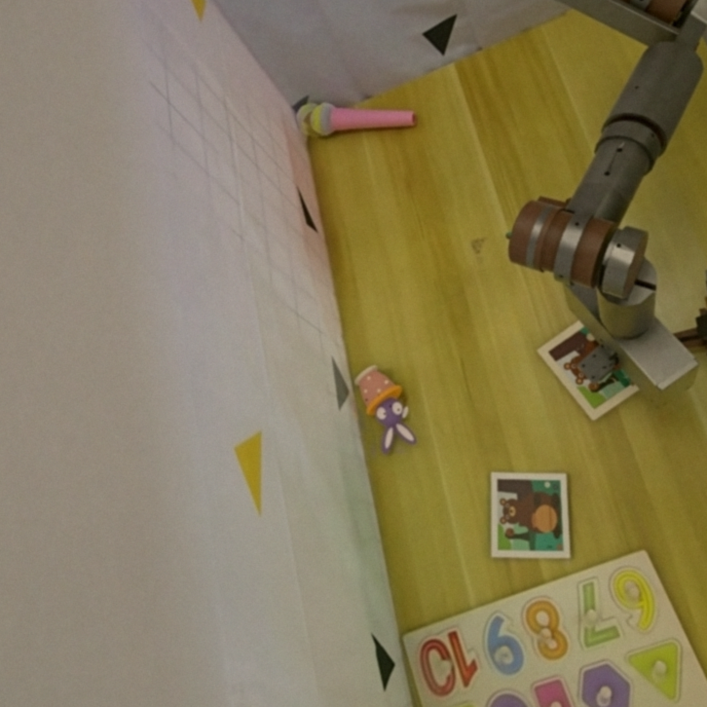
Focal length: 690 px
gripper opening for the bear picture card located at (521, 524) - 8.5 cm
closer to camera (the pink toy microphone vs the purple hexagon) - the purple hexagon
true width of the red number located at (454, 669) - 6.8 cm
